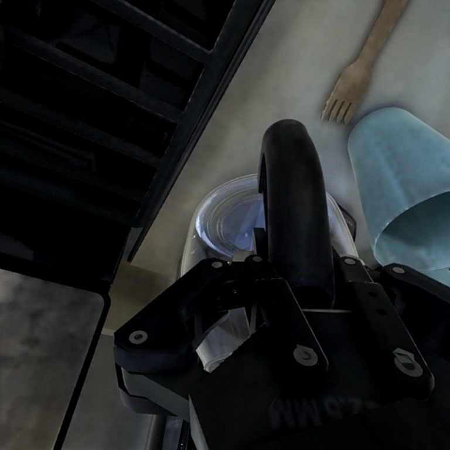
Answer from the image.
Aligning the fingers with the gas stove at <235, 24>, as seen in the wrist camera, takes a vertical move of 126 millimeters up.
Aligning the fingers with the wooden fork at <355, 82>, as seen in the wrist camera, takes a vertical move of 96 millimeters up.
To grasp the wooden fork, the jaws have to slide right.
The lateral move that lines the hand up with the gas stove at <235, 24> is 32 millimeters left.
